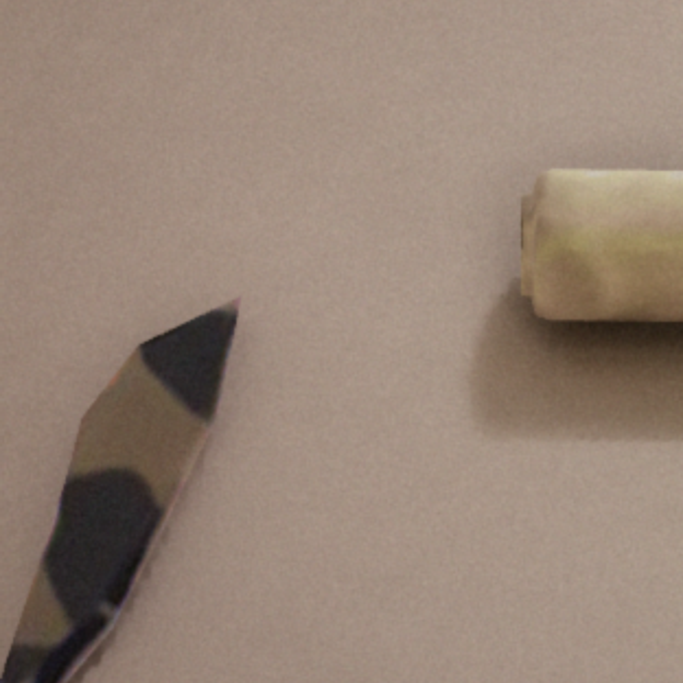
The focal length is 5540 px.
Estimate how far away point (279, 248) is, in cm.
60.7
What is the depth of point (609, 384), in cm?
59.7
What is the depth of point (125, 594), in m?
0.57
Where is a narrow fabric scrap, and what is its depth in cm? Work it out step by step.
Pixel: (106, 473)
Opposite edges: (65, 483), (161, 530)
Size in the image = sqrt((161 - 65)**2 + (530 - 483)**2) = 107 px
True size ~ 1.2 cm
Distance = focal length * true size / size in the image = 5540 * 1.2 / 107 = 62.1 cm
